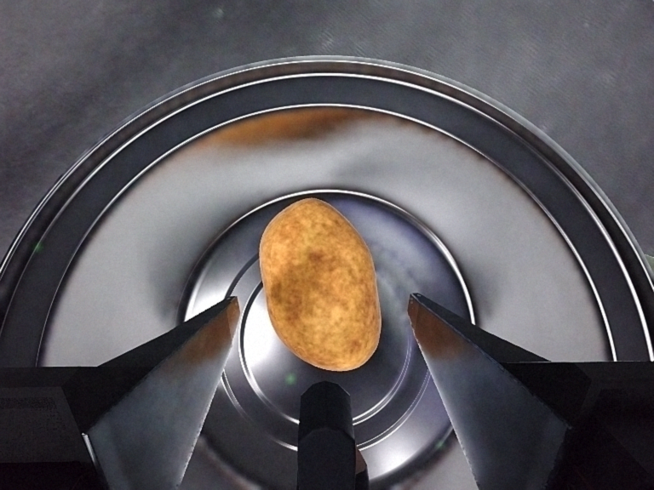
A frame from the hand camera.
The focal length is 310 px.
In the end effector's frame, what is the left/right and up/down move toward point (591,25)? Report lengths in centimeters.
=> Right 24.0 cm / up 15.6 cm
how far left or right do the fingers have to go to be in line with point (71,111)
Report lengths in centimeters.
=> Left 21.1 cm
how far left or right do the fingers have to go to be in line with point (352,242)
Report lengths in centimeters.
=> Right 1.4 cm
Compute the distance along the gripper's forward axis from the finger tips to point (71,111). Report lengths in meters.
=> Around 0.172 m
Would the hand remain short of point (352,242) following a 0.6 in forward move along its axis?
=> Yep
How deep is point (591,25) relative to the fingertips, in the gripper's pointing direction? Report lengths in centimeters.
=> Around 20.8 cm
